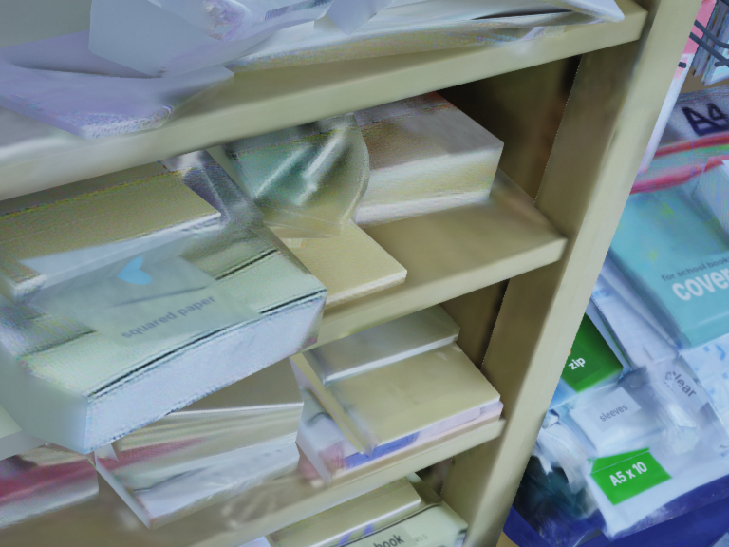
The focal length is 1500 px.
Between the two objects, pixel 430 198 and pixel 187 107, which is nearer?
pixel 187 107

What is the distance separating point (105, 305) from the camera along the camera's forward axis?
1030 millimetres

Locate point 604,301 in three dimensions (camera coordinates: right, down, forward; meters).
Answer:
(0.247, 0.029, 1.550)

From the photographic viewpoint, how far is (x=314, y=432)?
4.380ft

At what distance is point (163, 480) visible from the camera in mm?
1271

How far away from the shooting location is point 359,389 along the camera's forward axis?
1353 millimetres

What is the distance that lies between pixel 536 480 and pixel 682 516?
0.766 feet

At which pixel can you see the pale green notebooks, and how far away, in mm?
(106, 343), 1005 mm

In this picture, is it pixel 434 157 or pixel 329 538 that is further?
pixel 329 538

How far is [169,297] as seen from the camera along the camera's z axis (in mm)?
1050

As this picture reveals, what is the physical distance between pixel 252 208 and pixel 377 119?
0.181 m

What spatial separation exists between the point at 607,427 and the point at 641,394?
0.059 m

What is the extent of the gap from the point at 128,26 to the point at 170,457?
19.38 inches

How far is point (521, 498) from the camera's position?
1.535 meters

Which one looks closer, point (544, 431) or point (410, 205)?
point (410, 205)

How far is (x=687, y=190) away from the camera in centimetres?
166.9

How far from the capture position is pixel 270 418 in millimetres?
1295

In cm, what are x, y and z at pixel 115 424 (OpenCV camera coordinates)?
(-16.7, 10.1, 100.7)

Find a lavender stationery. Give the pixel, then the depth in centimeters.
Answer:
(110,91), 91.6 centimeters
